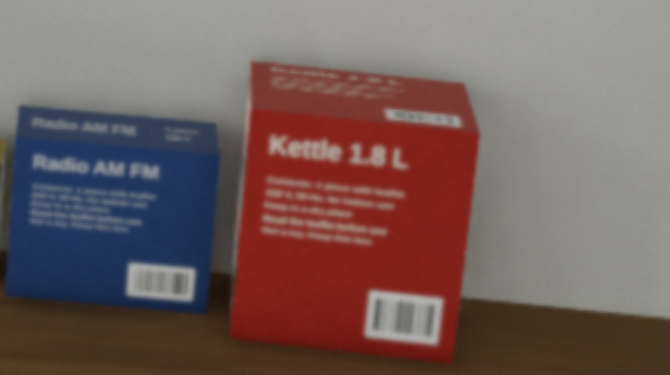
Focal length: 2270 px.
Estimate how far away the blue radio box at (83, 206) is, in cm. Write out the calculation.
Actual span ~ 17.7 cm
Endpoints: (11, 200), (213, 219)
Span in the image = sqrt((213 - 11)**2 + (219 - 200)**2) = 203 px
Depth = focal length * actual span / span in the image = 2270 * 17.7 / 203 = 197.9 cm
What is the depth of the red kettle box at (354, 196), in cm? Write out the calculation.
Actual span ~ 24.2 cm
Endpoints: (338, 350), (367, 73)
Span in the image = sqrt((367 - 338)**2 + (350 - 73)**2) = 279 px
Depth = focal length * actual span / span in the image = 2270 * 24.2 / 279 = 196.9 cm
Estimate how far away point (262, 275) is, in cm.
193.5
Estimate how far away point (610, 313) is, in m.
2.073
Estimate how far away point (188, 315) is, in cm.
199.4
